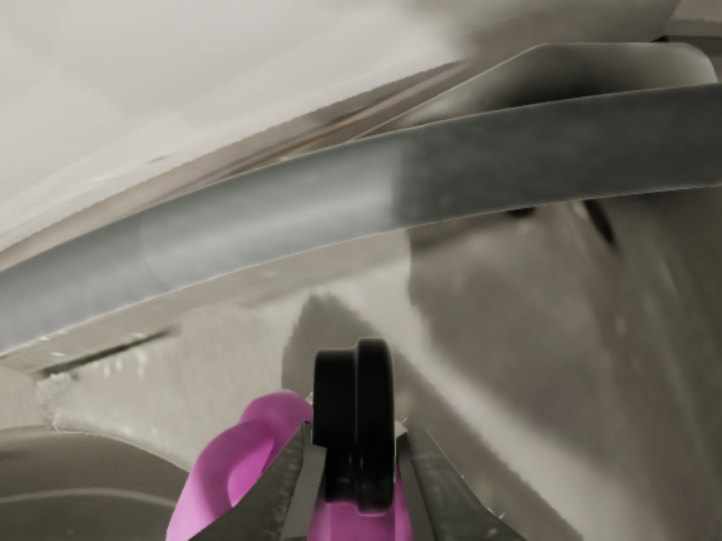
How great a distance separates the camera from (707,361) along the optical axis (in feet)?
0.47

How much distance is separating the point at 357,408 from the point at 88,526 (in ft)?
1.27

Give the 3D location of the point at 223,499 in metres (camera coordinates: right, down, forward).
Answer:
(-0.024, 0.040, 0.156)

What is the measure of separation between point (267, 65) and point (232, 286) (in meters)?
0.10

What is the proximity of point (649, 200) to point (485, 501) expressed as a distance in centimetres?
7.2

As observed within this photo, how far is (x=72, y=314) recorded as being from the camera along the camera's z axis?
15.2 cm

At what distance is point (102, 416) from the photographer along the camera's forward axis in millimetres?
261

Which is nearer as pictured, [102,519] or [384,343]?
[384,343]

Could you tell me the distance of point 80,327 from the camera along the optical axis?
23.7cm

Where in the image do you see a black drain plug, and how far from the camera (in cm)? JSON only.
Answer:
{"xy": [355, 438], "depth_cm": 12.6}

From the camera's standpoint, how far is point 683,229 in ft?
0.47

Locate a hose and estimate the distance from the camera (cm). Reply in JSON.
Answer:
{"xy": [161, 252], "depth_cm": 13.9}

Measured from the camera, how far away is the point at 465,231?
6.73 inches

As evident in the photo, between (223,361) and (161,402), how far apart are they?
0.03m

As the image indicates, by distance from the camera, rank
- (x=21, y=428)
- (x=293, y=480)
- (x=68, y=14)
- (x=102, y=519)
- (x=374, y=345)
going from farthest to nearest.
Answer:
(x=102, y=519), (x=21, y=428), (x=374, y=345), (x=293, y=480), (x=68, y=14)

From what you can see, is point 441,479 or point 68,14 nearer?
point 68,14

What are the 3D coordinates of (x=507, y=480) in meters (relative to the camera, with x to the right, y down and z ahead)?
(0.028, 0.040, 0.176)

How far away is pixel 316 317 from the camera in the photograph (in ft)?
0.66

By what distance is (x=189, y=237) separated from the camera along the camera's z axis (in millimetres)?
137
